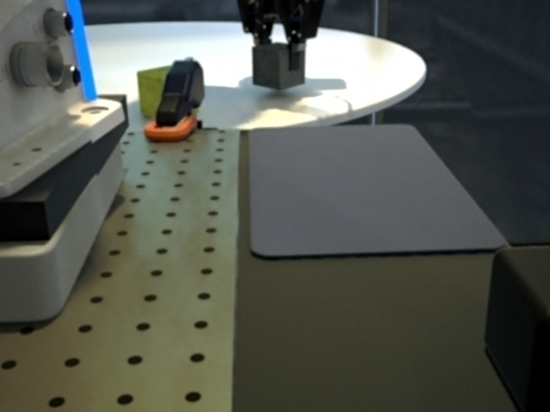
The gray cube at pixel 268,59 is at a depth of 95.3 cm.
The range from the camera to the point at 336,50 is 129.2 cm.
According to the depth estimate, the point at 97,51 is 132.7 cm from the camera.
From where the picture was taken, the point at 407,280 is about 37.6 cm away.
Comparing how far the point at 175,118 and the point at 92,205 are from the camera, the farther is the point at 175,118.
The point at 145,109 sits 87.9 cm from the camera.
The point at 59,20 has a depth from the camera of 38.9 cm.
